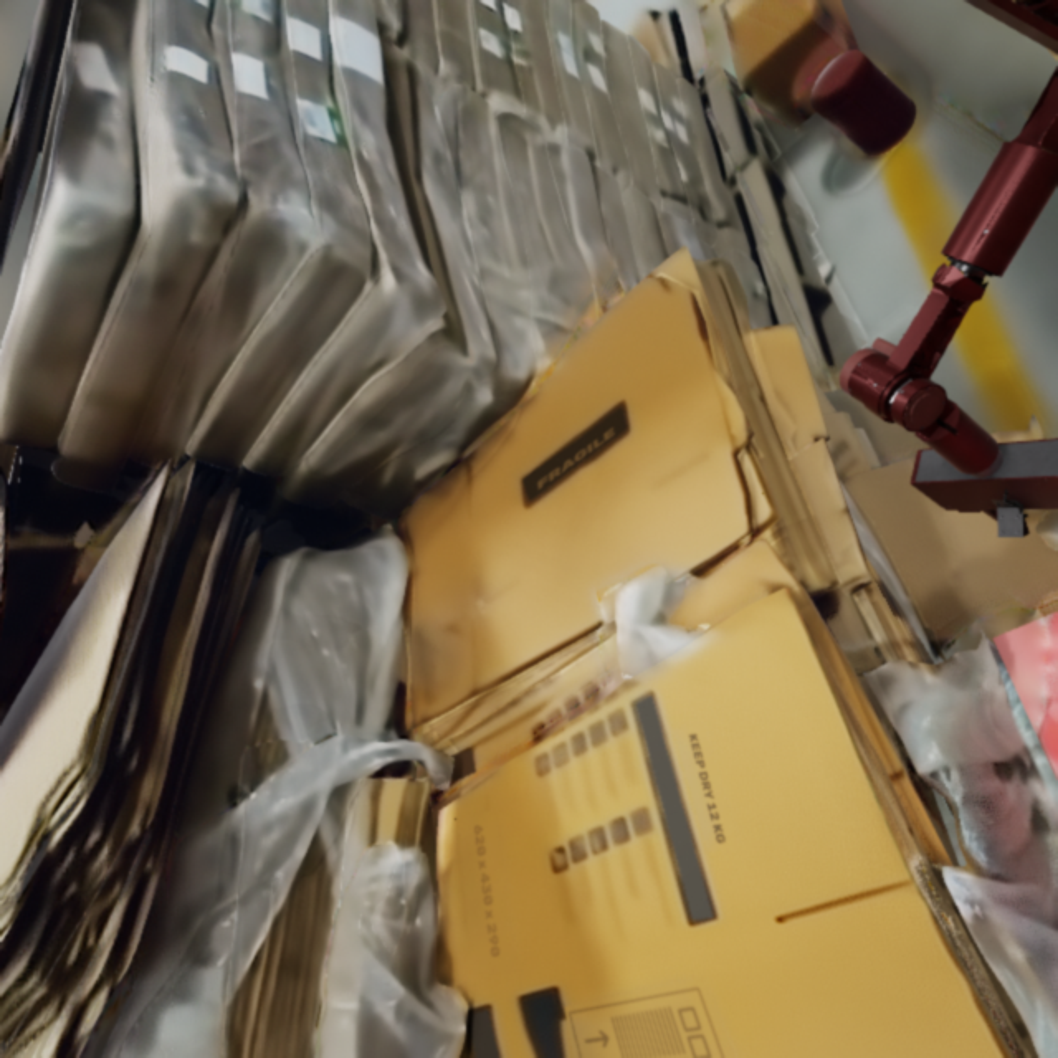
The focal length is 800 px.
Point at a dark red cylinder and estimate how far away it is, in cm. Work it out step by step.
Location: (880, 113)
Edge pixels: (823, 69), (904, 138)
Size in pixels = sqrt((904 - 823)**2 + (138 - 69)**2) = 106 px
True size ~ 28.0 cm
Depth = focal length * true size / size in pixels = 800 * 28.0 / 106 = 211.3 cm
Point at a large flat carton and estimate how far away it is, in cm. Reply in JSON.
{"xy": [665, 476], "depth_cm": 109.6}
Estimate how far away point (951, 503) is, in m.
0.945
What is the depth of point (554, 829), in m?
1.065
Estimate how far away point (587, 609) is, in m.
1.134
